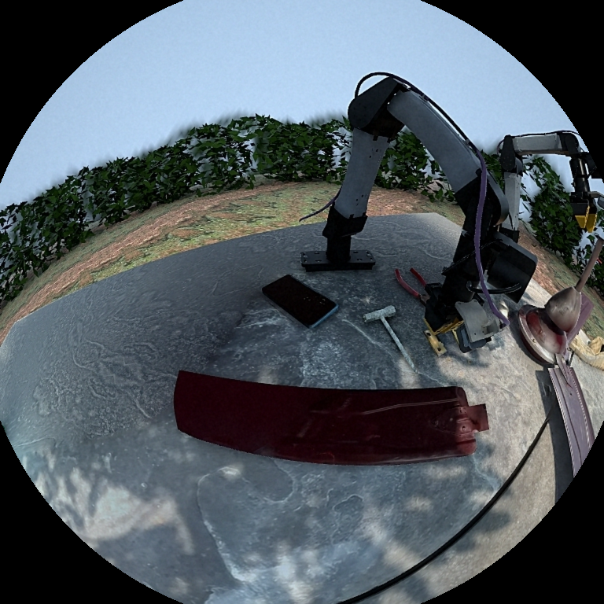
[request] If I drew a straight line from the black phone near x=300, y=302 to the fan motor hub near x=541, y=329, how long would it be (inches)? Return JSON.
[reply] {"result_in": 22.8}
[request] is point x=466, y=336 behind the black phone near x=300, y=302 depth-wise
Return JSON.
[reply] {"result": false}
[request] How far off is the loose maroon fan blade near x=326, y=432 from point x=371, y=408 (inches)? Return JSON.
[reply] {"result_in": 3.0}
[request] Which is farther from the spot the photo was taken from, the fan motor hub near x=541, y=329 or point x=435, y=124? Return JSON.
[reply] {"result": "fan motor hub near x=541, y=329"}
[request] how far away is the loose maroon fan blade near x=326, y=432 from the camera in this shot
Answer in inches. Return JSON.
[reply] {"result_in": 10.8}
[request] How long would a straight line from point x=349, y=240 to point x=385, y=86 be (inches)? Return JSON.
[reply] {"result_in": 14.5}
[request] whether point x=371, y=408 is farther from the viewer than point x=520, y=273
Return JSON.
[reply] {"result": true}
[request] Distance from camera: which is greater, point x=385, y=86 or point x=349, y=240? Return JSON.
[reply] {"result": "point x=349, y=240"}
